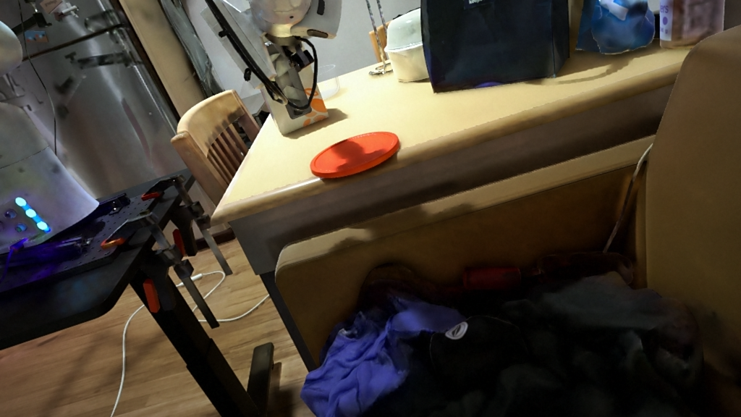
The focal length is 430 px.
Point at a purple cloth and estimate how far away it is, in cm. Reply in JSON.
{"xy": [352, 363], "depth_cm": 60.7}
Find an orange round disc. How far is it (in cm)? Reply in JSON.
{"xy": [339, 163], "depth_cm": 70.5}
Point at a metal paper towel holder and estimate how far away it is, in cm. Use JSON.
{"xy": [379, 67], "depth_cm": 135.3}
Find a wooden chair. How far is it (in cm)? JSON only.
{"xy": [214, 160], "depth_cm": 100.7}
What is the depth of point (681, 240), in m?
0.545
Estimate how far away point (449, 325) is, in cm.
59.1
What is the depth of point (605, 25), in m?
0.759
